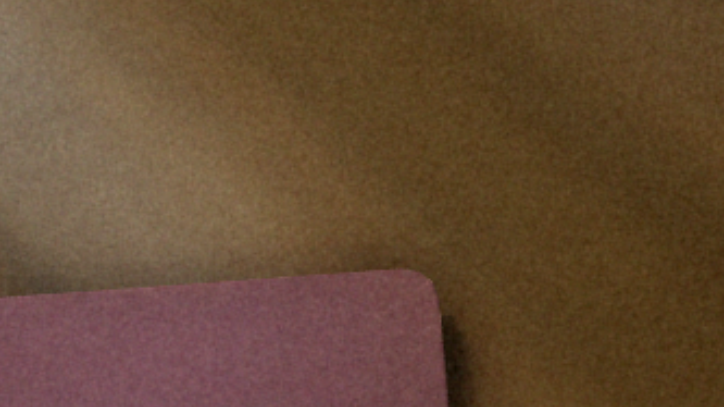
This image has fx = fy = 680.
So how far away from us is the surface at 462,310 in this picture? Give it in m. Reply in plain English.
Maybe 0.137 m.
Say how far the surface at 409,164 is from the surface at 92,35. Give it in m. Reply in plain English.
Straight line: 0.081 m.
Give an estimate of the distance between the surface at 31,77 and the surface at 9,355. Give it in m. Reply in plain English.
Estimated: 0.070 m.
Between the surface at 514,105 and the surface at 551,162, how far is it? Give it in m. Reply in plain English.
Best guess: 0.015 m.
Can you tell me which is farther away, the surface at 92,35 or the surface at 9,355? Reply in plain English.
The surface at 92,35, by depth.
The surface at 409,164 is how far from the camera? Give it in m. Reply in plain English.
0.148 m.
